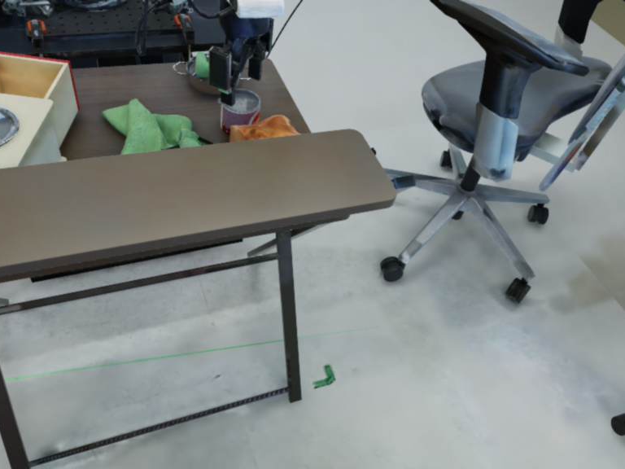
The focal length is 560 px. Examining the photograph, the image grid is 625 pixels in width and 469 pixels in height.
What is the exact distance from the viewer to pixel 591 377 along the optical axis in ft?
5.122

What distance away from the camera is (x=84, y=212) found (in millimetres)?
646

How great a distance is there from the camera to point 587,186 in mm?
2144

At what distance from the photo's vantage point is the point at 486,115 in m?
1.290

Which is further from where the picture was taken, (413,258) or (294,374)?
(413,258)

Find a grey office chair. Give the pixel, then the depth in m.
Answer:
[498, 122], 1.280 m

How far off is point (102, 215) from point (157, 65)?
20.66 inches

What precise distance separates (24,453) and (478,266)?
1.325m

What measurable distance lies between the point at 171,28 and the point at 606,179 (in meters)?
1.805

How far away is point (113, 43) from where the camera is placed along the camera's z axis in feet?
3.599

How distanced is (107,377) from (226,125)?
78.2cm

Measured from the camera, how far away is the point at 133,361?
56.75 inches

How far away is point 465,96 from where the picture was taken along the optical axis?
148.5 centimetres

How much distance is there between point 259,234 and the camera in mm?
842

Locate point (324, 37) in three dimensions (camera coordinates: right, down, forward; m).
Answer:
(0.057, -0.929, 2.657)

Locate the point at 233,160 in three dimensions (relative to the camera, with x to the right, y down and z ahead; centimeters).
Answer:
(-10.2, -9.5, 73.6)

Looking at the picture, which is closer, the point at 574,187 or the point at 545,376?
the point at 545,376

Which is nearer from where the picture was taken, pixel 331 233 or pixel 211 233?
pixel 211 233
